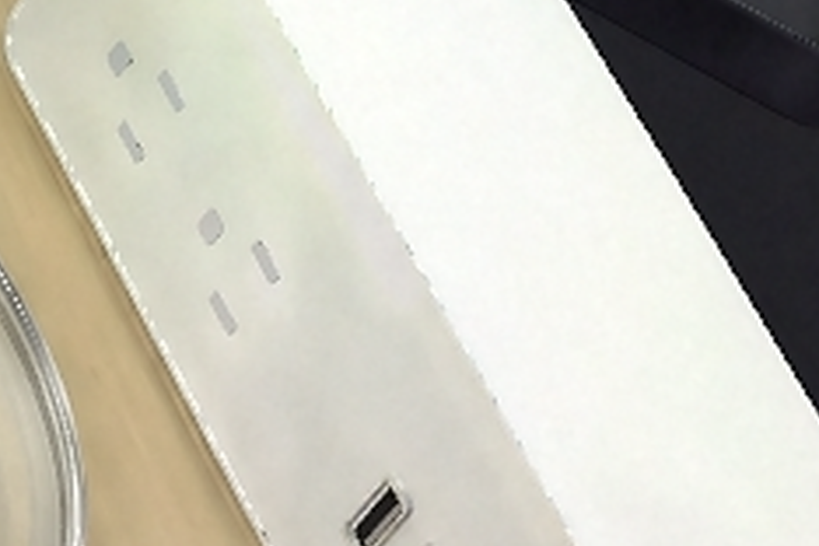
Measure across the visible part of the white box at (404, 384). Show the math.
Actual size ~ 9.2 cm
Edge pixels: (231, 488), (696, 210)
Size in pixels = sqrt((696 - 231)**2 + (488 - 210)**2) = 542 px
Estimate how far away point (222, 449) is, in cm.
86.2
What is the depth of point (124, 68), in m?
0.887
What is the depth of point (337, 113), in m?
0.847
